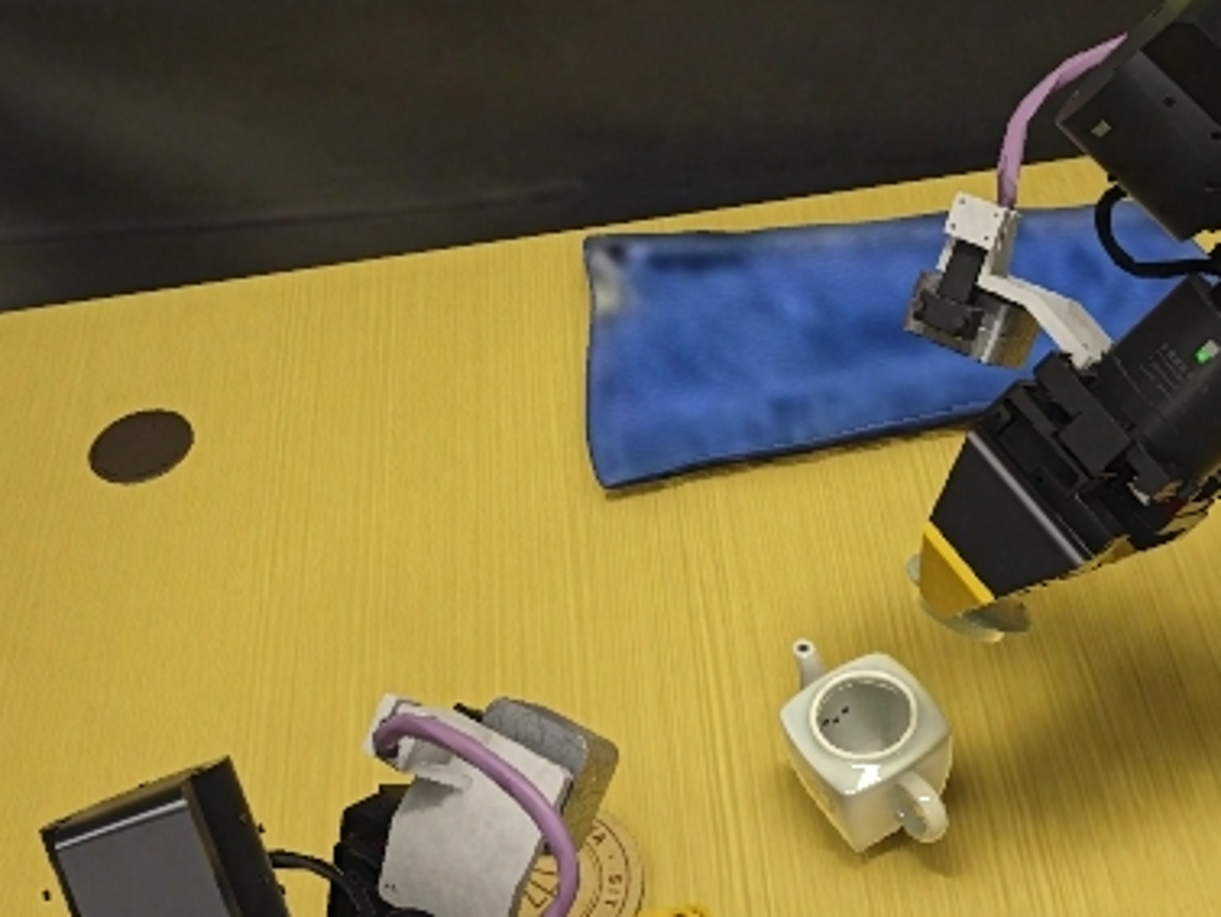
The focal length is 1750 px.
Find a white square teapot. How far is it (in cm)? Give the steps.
Location: (872, 743)
Edges: (866, 654), (866, 848)
Apparent size = 848 - 654 = 194 px
Actual size ≈ 8.6 cm
Depth = focal length × actual size / apparent size = 1750 × 8.6 / 194 = 77.6 cm
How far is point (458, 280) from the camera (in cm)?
108.7
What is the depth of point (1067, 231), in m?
1.035
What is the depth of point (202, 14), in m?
1.009
